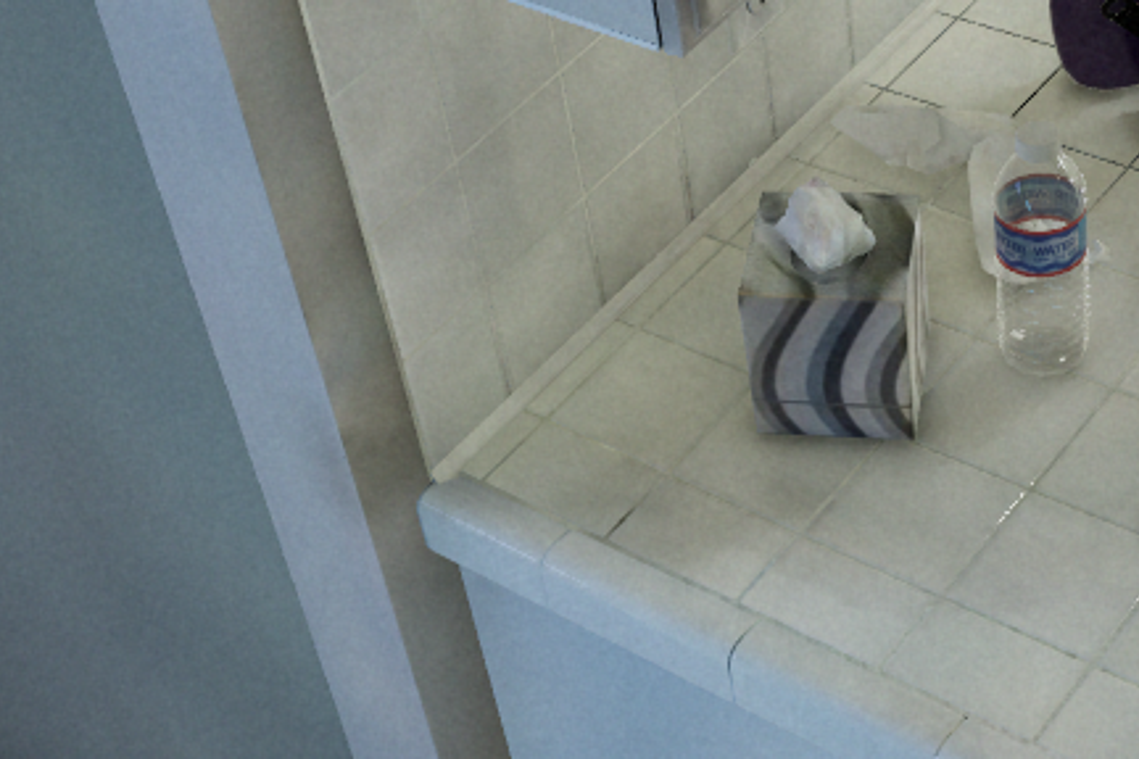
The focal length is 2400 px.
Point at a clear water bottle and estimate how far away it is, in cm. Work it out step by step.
Pixel: (1037, 309)
Endpoints: (994, 260), (1088, 260)
Span in pixels = 1088 - 994 = 94 px
Real span: about 6.3 cm
Distance from the camera = focal length * real span / span in pixels = 2400 * 6.3 / 94 = 160.9 cm
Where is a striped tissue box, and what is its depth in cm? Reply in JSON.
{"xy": [826, 333], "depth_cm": 161.4}
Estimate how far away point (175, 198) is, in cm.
155.9
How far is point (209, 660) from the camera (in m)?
2.043
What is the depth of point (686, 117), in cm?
180.8
